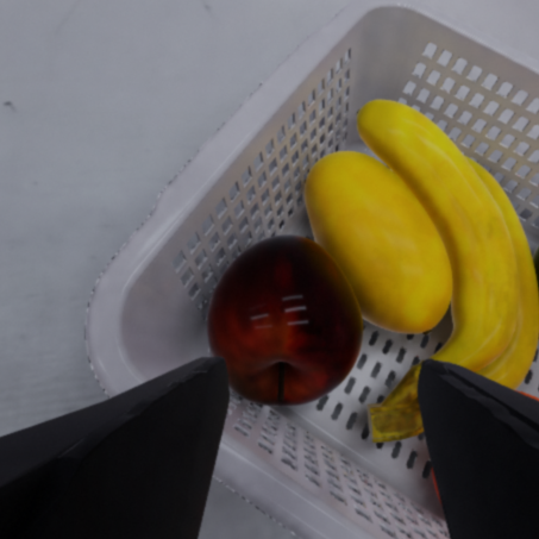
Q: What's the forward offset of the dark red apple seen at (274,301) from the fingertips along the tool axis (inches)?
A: About 3.1 inches
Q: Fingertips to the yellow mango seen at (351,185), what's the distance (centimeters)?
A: About 16.2 centimeters
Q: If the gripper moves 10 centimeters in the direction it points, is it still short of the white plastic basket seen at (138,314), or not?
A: No
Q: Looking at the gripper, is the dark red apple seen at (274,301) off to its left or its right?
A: Left
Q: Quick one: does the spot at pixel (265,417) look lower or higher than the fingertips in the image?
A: Lower
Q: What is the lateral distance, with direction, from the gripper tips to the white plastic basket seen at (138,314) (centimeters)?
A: 7.1 centimeters left
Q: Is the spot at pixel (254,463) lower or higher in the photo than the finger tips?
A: Lower
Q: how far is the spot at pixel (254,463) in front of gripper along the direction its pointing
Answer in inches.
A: About 0.6 inches
